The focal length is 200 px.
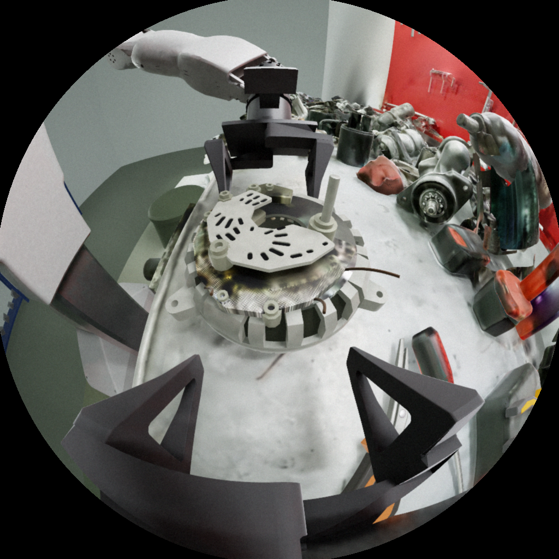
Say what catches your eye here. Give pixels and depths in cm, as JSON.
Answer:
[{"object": "red rag", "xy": [387, 182], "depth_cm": 28.1}, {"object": "grey starter motor", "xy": [430, 203], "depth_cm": 20.5}, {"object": "grey alternator housing", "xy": [283, 261], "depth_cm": 9.3}, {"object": "black starter barrel", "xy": [357, 143], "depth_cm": 32.5}]

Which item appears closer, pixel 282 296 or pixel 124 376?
pixel 282 296

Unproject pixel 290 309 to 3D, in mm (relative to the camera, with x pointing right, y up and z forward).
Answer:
(5, -15, 94)

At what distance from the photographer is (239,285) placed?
0.096m

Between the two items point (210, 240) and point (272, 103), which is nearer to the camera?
point (210, 240)

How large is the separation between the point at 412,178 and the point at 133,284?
100.6 cm

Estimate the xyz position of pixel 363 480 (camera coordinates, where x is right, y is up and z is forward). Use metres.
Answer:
(0.059, -0.141, 0.075)

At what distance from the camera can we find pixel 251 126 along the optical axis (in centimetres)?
16.4

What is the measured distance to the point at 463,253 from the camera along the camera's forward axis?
0.175m

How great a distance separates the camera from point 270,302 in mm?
89

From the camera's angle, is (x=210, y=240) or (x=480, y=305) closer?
(x=210, y=240)

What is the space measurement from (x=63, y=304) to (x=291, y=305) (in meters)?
0.405

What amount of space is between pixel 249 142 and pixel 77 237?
0.332m

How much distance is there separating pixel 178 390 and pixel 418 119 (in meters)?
0.892

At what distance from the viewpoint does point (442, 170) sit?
0.197m

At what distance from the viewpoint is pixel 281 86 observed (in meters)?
0.103

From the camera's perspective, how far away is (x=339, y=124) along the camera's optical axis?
0.427 meters

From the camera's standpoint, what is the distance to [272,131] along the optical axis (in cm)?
15.9
